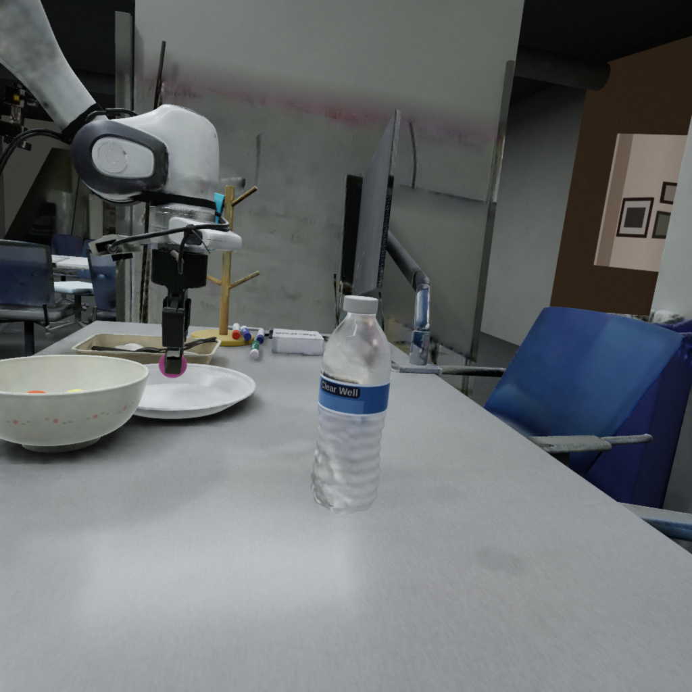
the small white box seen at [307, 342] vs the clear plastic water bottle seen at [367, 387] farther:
small white box
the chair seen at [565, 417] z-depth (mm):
1135
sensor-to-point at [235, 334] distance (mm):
1104
